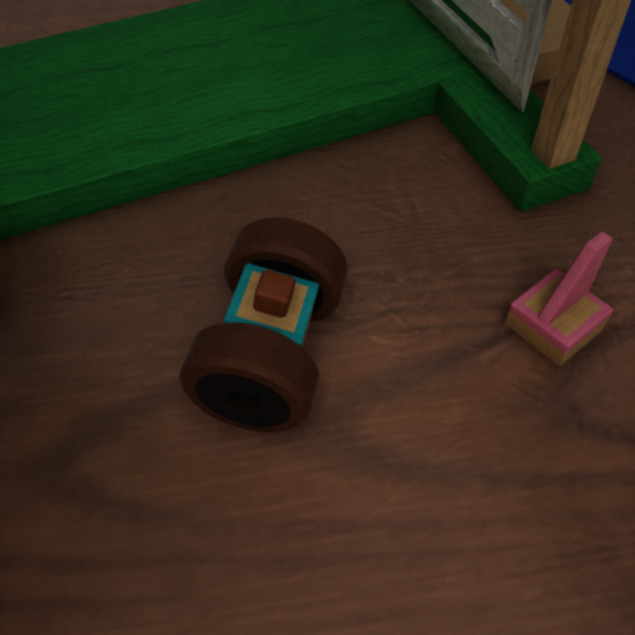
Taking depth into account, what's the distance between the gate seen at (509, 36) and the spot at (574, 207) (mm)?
93 mm
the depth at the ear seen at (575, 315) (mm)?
284 mm
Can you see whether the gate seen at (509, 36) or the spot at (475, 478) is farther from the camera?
The gate seen at (509, 36)
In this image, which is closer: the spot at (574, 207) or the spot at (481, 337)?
The spot at (481, 337)
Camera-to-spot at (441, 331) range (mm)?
301 mm
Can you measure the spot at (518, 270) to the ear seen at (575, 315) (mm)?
45 mm
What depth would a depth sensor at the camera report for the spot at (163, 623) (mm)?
230 mm
